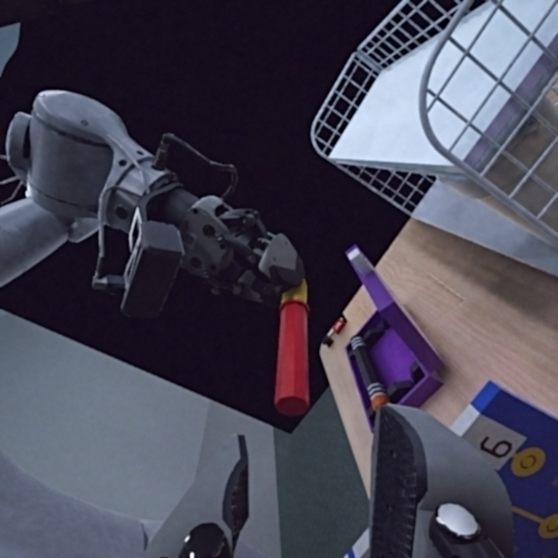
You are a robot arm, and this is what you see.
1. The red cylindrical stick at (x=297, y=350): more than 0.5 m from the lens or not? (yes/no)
no
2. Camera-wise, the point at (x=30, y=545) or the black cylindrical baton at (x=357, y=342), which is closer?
the point at (x=30, y=545)
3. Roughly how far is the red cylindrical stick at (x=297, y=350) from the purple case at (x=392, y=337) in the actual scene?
0.296 m
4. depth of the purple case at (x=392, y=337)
0.499 m
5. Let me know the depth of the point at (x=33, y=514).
0.237 m
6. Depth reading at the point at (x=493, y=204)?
0.288 m
